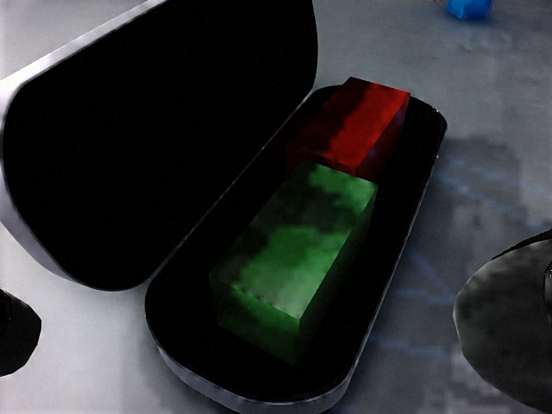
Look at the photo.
What's the camera depth reading for the surface at (x=392, y=92)? Answer in metres. Digits only.
Answer: 0.186
From the camera's viewpoint, is the green rectangular block at (x=286, y=269) closer in than the surface at (x=474, y=362)?
Answer: Nope
which one closer to camera, the surface at (x=36, y=162) or the surface at (x=189, y=226)?
Answer: surface at (x=36, y=162)
How much distance lies between the green rectangular block at (x=286, y=269) and the surface at (x=250, y=65), point to point? Answer in metres. Digits only.
Answer: 0.112
Please compute the straight-line distance between the surface at (x=474, y=362) and the surface at (x=36, y=162). Answer in metres. Digits only.
Answer: 0.117
